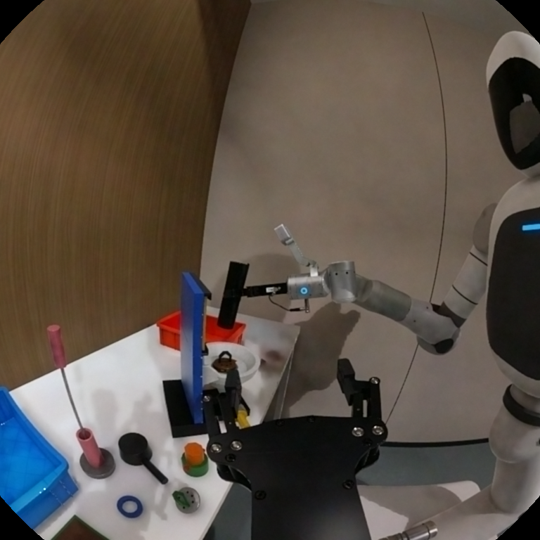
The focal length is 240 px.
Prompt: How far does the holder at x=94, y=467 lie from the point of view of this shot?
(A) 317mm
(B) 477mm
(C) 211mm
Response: (C)

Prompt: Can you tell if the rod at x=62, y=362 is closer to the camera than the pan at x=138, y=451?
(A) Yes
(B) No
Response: (A)

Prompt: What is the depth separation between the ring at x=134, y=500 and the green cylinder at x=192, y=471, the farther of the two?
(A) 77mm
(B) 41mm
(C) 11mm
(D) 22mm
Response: (A)

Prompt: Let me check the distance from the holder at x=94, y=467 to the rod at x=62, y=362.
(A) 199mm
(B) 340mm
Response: (A)

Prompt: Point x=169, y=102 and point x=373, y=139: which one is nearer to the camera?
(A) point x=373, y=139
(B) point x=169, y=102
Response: (B)

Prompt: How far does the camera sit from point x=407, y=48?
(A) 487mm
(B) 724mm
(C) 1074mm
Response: (B)

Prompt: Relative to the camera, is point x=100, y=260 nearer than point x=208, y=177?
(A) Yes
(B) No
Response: (A)

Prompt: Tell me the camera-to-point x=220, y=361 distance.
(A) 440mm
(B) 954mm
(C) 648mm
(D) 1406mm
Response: (A)

